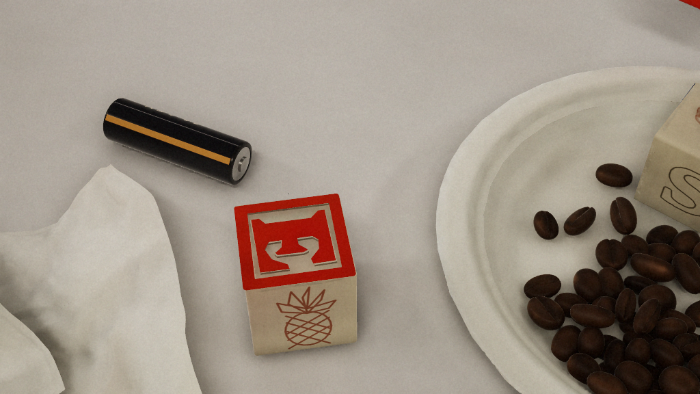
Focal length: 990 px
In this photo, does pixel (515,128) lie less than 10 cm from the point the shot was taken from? No.
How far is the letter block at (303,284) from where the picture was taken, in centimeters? Roughly 25.3 cm.
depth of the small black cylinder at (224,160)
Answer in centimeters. Roughly 30.7 cm.
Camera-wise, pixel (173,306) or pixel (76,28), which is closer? Pixel (173,306).
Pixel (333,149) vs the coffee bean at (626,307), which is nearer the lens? The coffee bean at (626,307).
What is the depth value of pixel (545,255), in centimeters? Roughly 29.6 cm.
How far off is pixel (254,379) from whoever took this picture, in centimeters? Roughly 27.1 cm.
